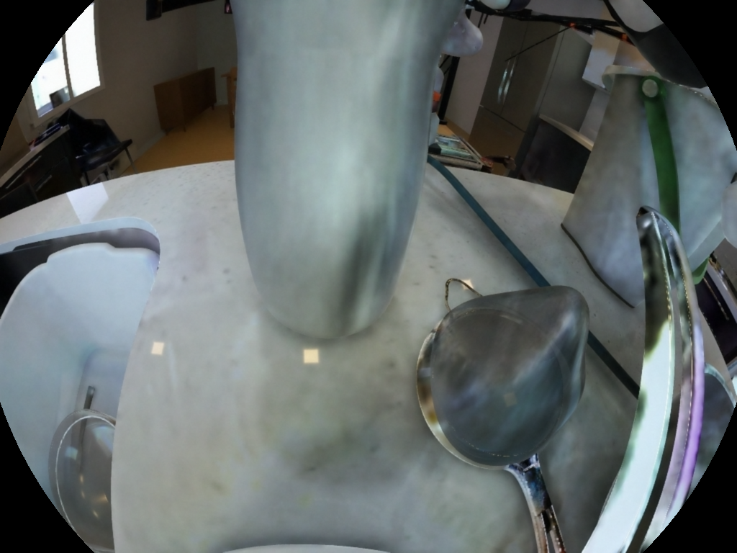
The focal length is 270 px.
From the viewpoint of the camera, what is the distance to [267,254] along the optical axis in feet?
0.32

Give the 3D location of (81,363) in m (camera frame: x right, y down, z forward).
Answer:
(-0.488, 0.149, 0.248)

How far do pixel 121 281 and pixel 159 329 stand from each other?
0.18 m

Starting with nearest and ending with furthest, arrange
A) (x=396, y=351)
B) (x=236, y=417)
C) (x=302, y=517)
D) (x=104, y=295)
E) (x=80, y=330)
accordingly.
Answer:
(x=302, y=517) < (x=236, y=417) < (x=396, y=351) < (x=104, y=295) < (x=80, y=330)

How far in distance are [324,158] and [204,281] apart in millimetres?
135

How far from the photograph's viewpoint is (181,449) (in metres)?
0.09

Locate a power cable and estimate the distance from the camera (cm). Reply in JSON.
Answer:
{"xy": [488, 222], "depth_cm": 21.8}

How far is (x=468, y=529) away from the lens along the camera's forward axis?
0.08 meters

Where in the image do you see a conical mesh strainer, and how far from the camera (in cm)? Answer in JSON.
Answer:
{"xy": [490, 369], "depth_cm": 10.5}

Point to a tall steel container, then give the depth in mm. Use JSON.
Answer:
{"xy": [332, 76], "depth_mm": 53}

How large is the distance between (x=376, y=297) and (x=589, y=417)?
168mm

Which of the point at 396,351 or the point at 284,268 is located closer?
the point at 284,268

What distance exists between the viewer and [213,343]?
0.13 m

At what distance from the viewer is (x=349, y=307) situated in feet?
0.38

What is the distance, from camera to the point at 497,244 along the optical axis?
0.22 meters

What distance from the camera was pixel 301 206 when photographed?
0.254 ft

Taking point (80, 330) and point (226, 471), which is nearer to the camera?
point (226, 471)

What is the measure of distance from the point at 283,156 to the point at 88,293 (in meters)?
0.38

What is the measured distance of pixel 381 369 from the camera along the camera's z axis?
135 mm

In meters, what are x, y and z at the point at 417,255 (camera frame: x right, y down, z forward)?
(0.036, -0.016, 0.197)
